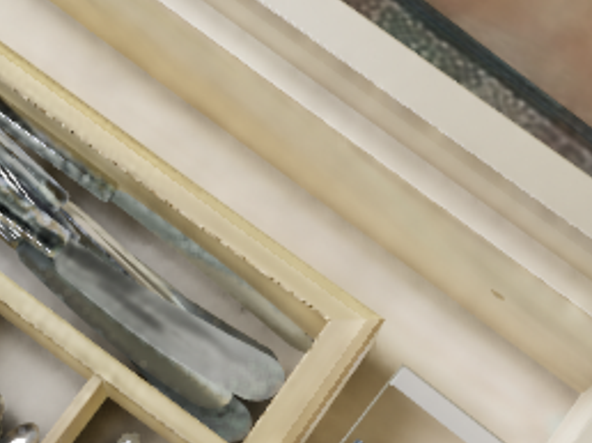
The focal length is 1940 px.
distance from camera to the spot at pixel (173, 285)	34.2 inches
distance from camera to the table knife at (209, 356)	32.6 inches
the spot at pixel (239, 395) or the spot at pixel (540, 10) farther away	the spot at pixel (540, 10)
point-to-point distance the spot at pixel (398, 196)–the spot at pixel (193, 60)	4.3 inches
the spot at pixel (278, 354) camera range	34.0 inches
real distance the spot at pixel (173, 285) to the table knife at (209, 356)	2.0 inches
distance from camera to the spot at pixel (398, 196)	31.7 inches
